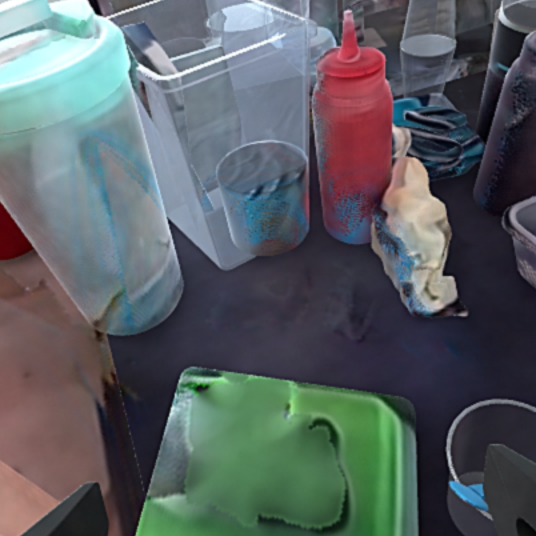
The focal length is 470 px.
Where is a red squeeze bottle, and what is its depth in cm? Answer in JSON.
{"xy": [368, 158], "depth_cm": 38.2}
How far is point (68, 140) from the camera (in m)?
0.28
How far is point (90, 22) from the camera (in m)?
0.30
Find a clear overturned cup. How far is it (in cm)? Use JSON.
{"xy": [439, 32], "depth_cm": 52.8}
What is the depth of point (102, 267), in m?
0.35
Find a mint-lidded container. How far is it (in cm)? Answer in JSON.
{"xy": [119, 238], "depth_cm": 33.7}
